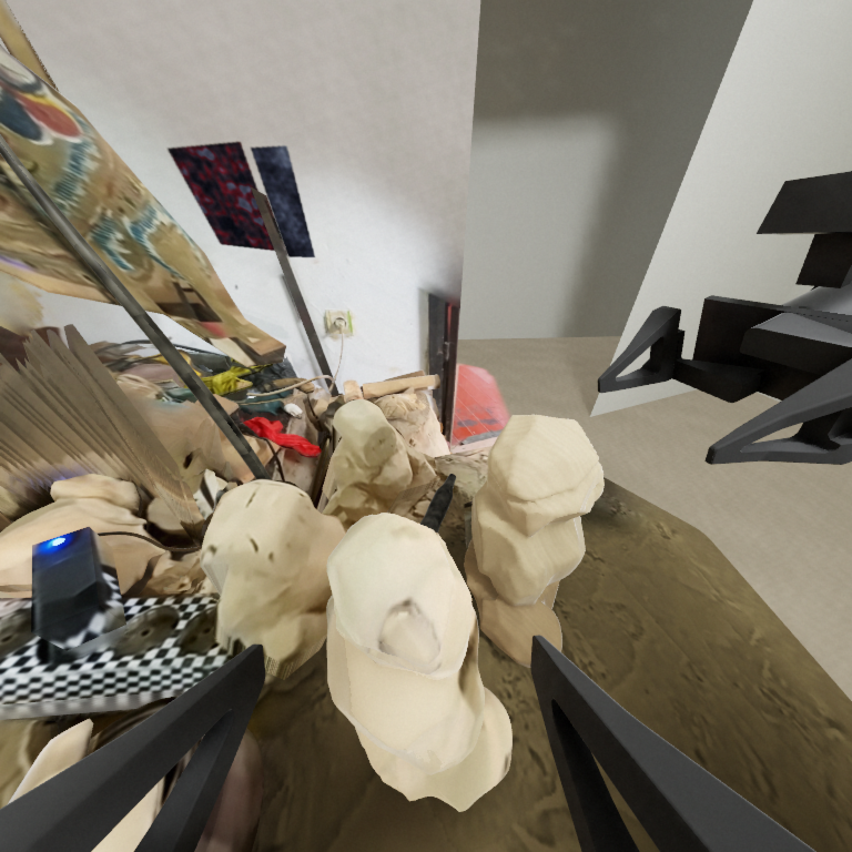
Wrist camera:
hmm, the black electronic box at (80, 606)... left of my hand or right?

Left.

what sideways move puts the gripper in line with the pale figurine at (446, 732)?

0.018m right.

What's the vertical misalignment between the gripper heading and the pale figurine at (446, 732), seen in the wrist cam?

0.055m down.

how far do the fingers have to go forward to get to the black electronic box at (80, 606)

0.071m.

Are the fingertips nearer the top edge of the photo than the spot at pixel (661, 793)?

Yes.

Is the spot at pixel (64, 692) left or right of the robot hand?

Left.

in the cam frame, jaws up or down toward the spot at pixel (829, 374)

Up.

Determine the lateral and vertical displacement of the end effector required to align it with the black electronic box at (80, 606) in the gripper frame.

0.203m left, 0.045m down.

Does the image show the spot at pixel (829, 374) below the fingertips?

No.

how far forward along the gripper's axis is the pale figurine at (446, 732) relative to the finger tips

0.016m.

